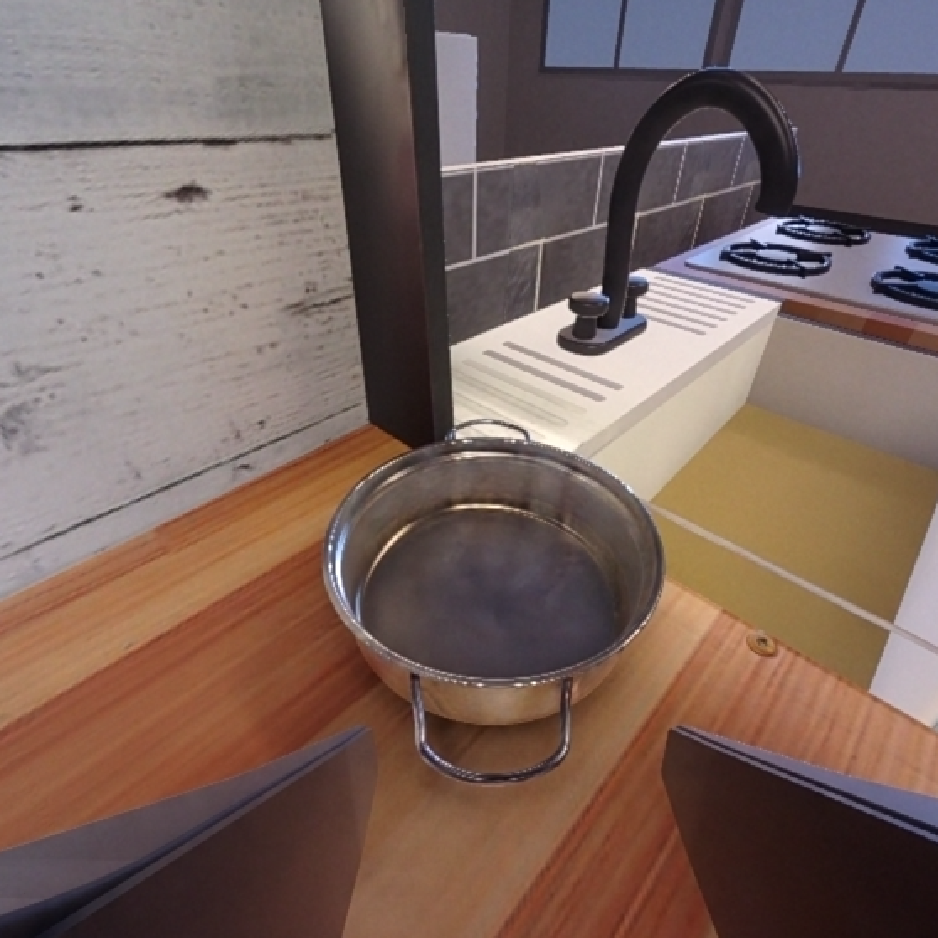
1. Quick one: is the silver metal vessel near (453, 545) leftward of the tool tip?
Yes
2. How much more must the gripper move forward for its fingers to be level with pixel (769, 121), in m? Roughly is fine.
0.21 metres
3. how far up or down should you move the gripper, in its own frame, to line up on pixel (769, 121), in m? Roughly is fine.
Up 0.13 metres
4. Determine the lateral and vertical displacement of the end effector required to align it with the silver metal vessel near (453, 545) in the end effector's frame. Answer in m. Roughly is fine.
Left 0.02 metres and down 0.02 metres
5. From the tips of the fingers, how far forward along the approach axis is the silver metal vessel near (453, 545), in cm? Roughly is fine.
10 centimetres
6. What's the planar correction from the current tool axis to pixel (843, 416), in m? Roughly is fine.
Right 0.27 metres and down 0.05 metres
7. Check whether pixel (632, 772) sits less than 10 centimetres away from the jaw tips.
Yes
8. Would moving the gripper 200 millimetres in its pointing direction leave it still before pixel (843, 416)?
Yes
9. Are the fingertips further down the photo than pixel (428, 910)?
No
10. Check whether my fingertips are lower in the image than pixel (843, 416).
Yes
